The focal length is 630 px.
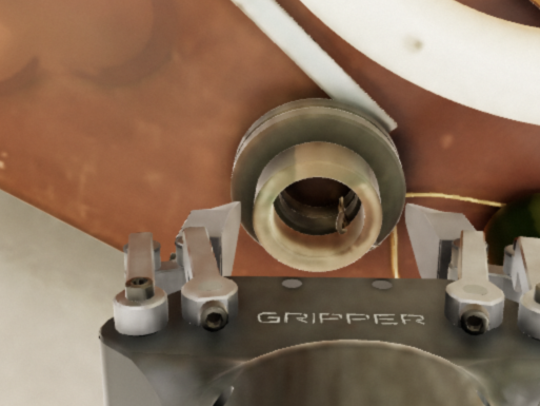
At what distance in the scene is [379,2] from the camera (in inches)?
5.94

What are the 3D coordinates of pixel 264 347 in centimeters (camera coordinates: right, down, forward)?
(-0.1, 2.6, 11.6)

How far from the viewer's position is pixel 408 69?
0.528 feet

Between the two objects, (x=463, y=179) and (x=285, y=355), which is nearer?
(x=285, y=355)

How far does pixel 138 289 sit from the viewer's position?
11.9 centimetres

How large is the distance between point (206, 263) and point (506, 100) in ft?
0.29

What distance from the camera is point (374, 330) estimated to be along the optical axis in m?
0.12

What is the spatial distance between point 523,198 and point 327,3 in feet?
0.48

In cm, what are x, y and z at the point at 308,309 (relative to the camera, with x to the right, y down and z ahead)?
(0.8, 2.2, 13.0)

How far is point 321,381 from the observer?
84 mm

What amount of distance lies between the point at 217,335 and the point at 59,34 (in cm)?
16.1

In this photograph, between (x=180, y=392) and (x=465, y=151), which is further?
(x=465, y=151)

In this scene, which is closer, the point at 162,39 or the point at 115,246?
the point at 162,39

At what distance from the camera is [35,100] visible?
0.826 ft

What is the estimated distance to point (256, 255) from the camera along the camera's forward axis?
28.8 centimetres

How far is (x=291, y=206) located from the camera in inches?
10.36

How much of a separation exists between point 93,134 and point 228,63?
6.4 centimetres
